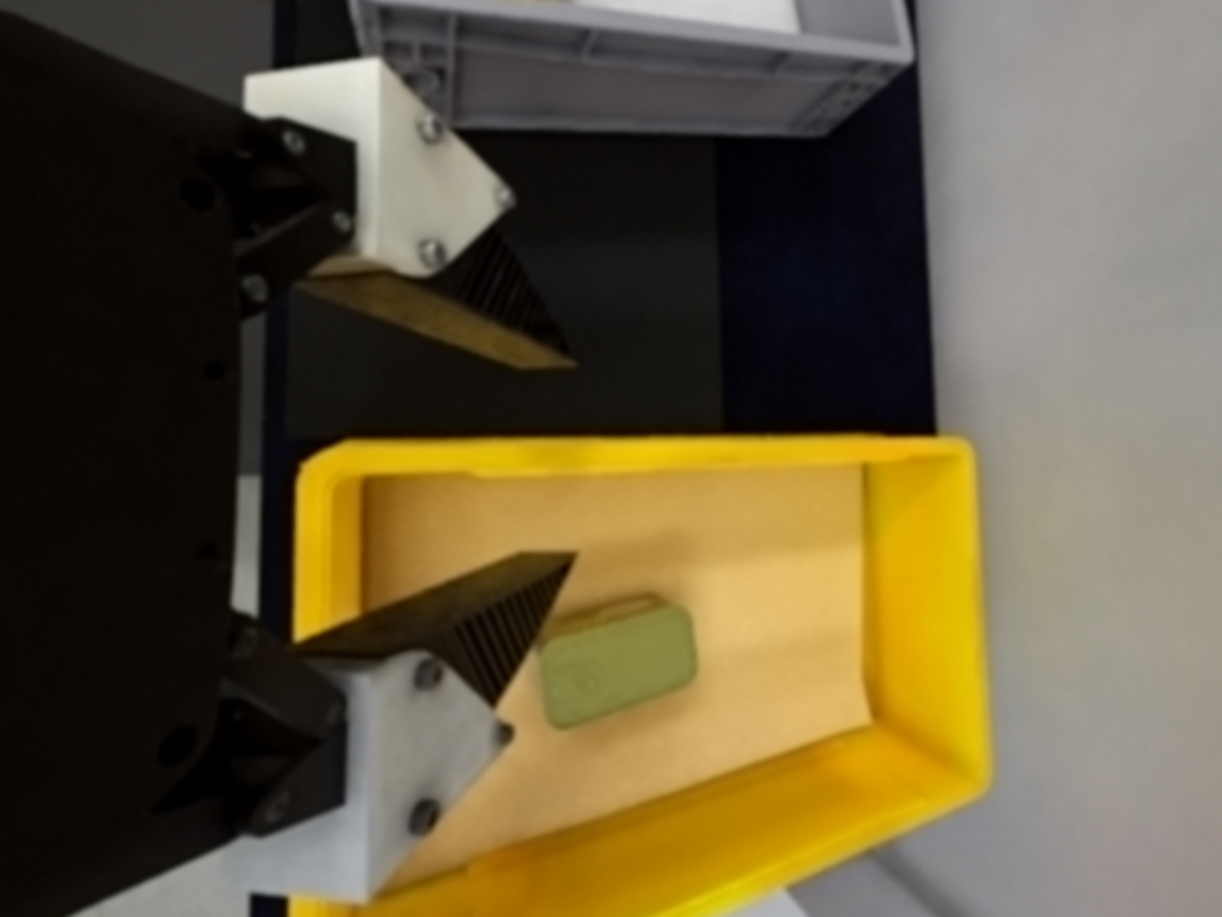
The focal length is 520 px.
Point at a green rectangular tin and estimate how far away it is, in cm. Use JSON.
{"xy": [652, 637], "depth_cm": 35.5}
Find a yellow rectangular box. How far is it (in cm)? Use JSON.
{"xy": [931, 721], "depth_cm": 44.6}
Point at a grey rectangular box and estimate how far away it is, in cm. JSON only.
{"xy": [578, 69], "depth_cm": 35.0}
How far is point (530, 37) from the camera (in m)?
0.312
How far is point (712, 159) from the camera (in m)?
0.461
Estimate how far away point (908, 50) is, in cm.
41.5
